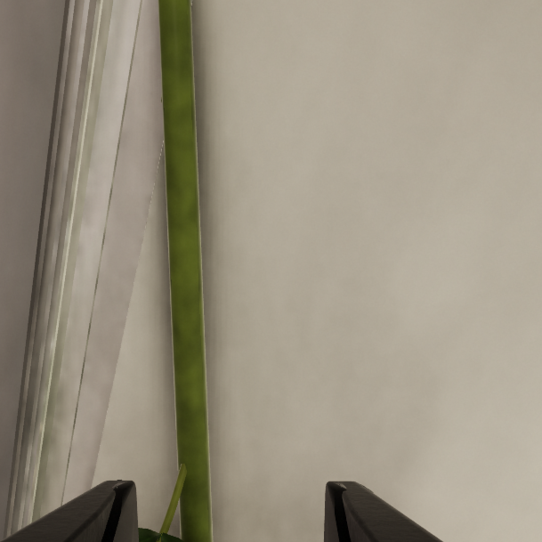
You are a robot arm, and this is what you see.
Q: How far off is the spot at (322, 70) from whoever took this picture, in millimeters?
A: 138 millimeters
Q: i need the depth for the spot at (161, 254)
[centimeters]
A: 15.9 centimeters
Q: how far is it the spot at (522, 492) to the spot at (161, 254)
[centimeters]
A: 9.4 centimeters
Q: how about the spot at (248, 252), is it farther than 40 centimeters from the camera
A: No
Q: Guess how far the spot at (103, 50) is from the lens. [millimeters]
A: 171 millimeters
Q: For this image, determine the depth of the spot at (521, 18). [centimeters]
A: 13.0 centimeters
